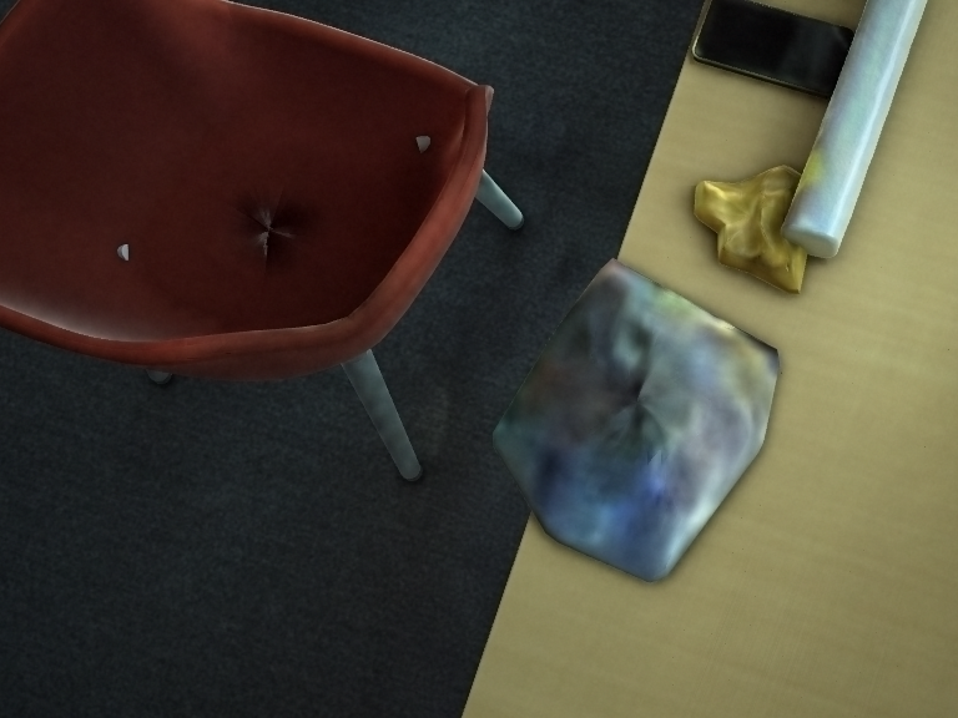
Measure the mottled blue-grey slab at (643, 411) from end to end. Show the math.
Real span: about 25.5 cm
Edges: (563, 544), (705, 310)
Apparent span = sqrt((705 - 563)^2 + (544 - 310)^2) = 274 px
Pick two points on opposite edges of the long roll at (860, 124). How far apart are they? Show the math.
Real span: about 5.5 cm
Edges: (825, 111), (880, 132)
Apparent span = sqrt((880 - 825)^2 + (132 - 111)^2) = 59 px
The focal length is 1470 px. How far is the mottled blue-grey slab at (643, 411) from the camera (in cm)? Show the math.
Depth = focal length * real span / apparent span = 1470 * 25.5 / 274 = 136.8 cm
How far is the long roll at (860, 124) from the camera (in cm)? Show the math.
Depth = focal length * real span / apparent span = 1470 * 5.5 / 59 = 137.0 cm
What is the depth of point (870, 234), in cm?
139.9
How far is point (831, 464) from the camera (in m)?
1.35
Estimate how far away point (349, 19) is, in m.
2.29
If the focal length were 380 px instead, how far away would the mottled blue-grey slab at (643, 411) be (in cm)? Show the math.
Depth = focal length * real span / apparent span = 380 * 25.5 / 274 = 35.4 cm
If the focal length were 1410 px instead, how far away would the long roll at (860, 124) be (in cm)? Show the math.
Depth = focal length * real span / apparent span = 1410 * 5.5 / 59 = 131.4 cm
